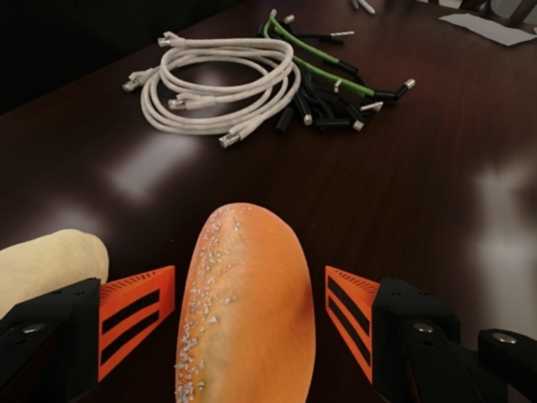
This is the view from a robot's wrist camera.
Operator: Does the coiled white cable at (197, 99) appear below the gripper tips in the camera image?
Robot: no
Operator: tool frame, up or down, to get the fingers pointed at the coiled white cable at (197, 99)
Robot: up
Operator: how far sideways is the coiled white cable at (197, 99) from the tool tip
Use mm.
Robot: left by 64 mm
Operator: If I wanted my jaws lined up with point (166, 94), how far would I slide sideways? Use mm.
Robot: left by 121 mm
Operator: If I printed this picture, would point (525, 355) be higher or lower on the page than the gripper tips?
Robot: lower
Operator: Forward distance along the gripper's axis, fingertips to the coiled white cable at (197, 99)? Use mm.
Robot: 108 mm
